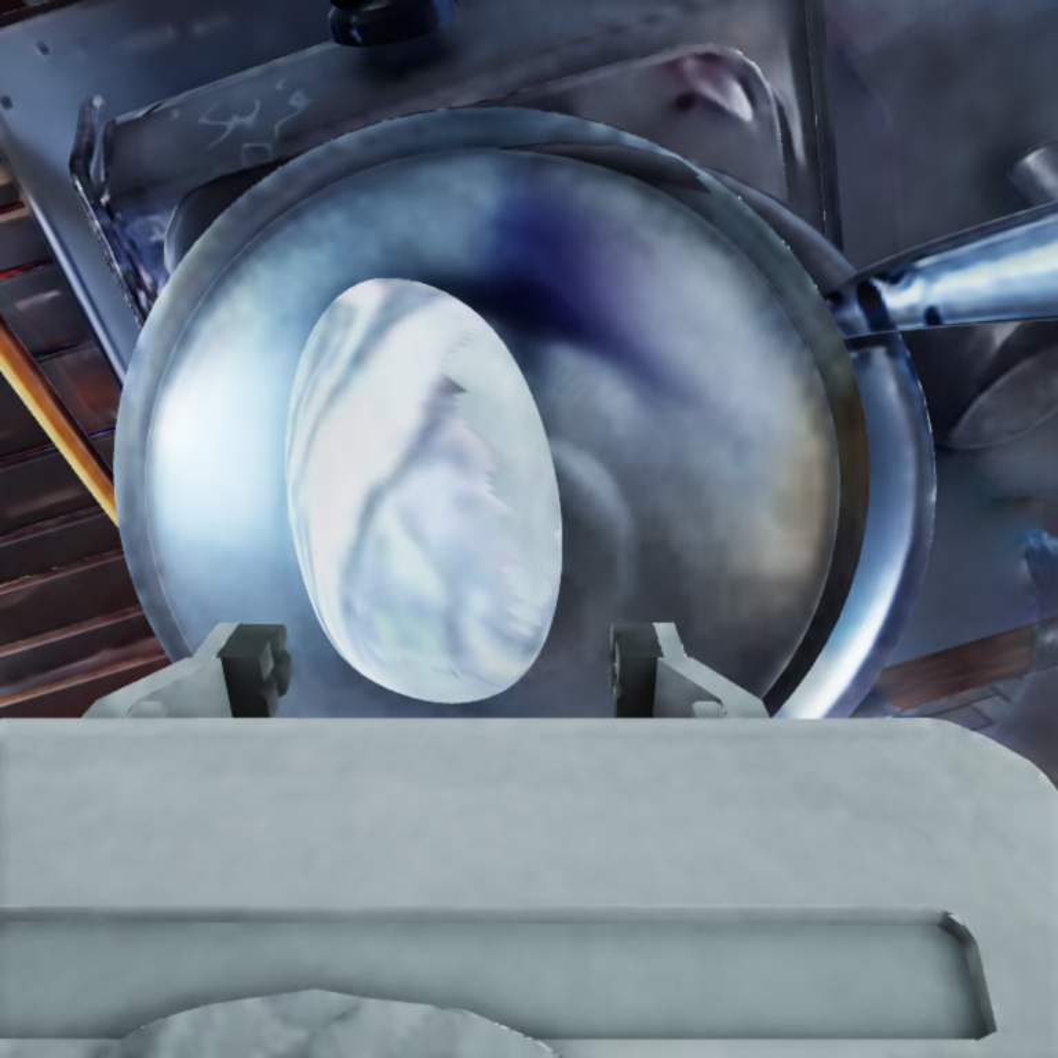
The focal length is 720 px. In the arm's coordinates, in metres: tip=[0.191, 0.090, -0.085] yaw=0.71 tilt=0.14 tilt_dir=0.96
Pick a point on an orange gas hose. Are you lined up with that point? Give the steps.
Orange gas hose: pixel (29, 385)
Going straight down, the gripper lands at: (449, 632)
Offset right in the picture ≈ -0.208 m
Offset up in the picture ≈ 0.023 m
Picture right, in the arm's axes = (cos(yaw), sin(yaw)) = (cos(0.71), sin(0.71)) = (0.758, 0.652)
Picture up, in the arm's axes = (-sin(yaw), cos(yaw)) = (-0.652, 0.758)
Move = offset right × picture right + offset up × picture up = -0.208 × (0.758, 0.652) + 0.023 × (-0.652, 0.758) = (-0.173, -0.118) m
Target = tip + move = (0.191, 0.090) + (-0.173, -0.118) = (0.018, -0.028) m
Length of the move = √((-0.173)² + (-0.118)²) = 0.209 m
Lined up (within 0.02 m)? 0.209 ≥ 0.02, so no
